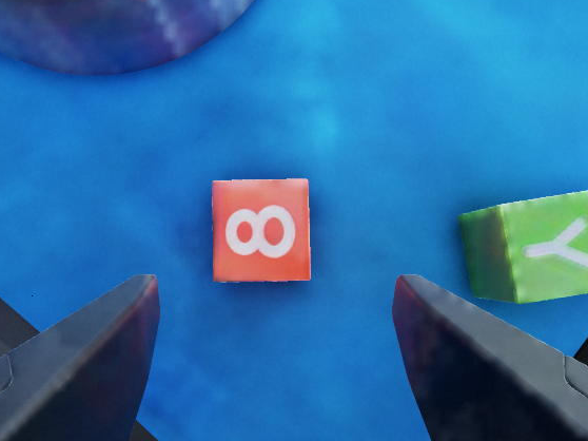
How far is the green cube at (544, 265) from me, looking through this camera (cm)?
Looking through the camera, the green cube at (544, 265) is about 13.3cm away.
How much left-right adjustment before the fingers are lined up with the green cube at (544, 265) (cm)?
The left/right displacement of the green cube at (544, 265) relative to the tool tip is 8.0cm right.
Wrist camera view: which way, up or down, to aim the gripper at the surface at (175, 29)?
From the wrist cam's viewpoint, getting the tool on the surface at (175, 29) means going up.
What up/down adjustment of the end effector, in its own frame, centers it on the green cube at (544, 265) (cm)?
For the arm to point straight at the green cube at (544, 265), its up/down shift in the tool frame is 1.2cm down.
